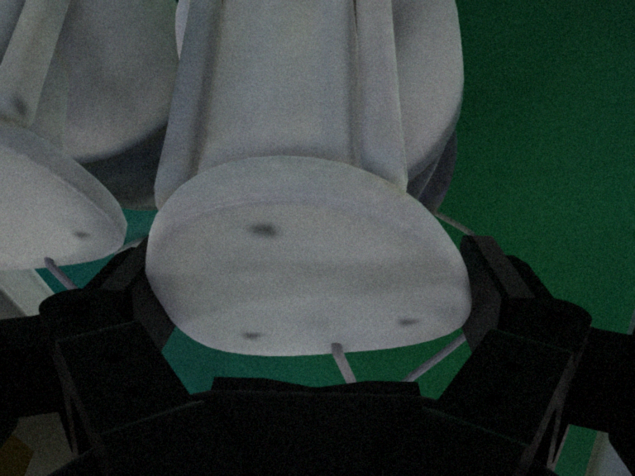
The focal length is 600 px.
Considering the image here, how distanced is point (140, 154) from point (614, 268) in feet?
1.023

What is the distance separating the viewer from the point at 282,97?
0.396ft

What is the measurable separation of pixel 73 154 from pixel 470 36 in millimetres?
186

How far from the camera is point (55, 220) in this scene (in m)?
0.187

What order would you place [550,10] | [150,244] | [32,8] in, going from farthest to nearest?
[550,10] → [32,8] → [150,244]

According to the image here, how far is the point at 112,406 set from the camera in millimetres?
73

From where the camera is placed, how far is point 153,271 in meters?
0.120

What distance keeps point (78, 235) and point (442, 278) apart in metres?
0.126

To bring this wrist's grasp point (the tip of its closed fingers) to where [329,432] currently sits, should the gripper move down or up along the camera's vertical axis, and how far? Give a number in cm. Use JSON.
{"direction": "down", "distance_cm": 1.8}

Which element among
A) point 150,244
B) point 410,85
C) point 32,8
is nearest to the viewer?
point 150,244

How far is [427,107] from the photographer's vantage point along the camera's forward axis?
0.552 feet

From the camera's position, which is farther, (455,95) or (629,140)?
(629,140)

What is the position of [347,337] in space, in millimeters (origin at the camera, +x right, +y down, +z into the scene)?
(8, 26, 154)

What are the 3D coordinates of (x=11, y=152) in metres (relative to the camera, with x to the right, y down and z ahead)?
(-0.081, -0.023, 0.157)

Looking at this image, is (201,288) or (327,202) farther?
(201,288)

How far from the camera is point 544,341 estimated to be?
98 millimetres

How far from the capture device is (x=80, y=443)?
90 mm

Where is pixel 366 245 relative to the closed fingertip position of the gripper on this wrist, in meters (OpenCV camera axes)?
(0.008, -0.006, -0.043)

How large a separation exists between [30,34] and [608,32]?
24.4cm

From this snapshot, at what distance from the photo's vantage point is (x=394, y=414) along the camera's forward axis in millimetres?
82

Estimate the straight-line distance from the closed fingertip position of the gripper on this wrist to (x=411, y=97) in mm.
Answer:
51

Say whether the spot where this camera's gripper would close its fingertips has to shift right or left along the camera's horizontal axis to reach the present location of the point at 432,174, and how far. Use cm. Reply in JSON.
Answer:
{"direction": "right", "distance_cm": 4.0}

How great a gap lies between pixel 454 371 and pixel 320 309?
390mm

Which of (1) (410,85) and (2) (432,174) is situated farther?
(2) (432,174)

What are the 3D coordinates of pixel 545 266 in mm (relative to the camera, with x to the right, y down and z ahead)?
(152, 19, 396)

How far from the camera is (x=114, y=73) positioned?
212 millimetres
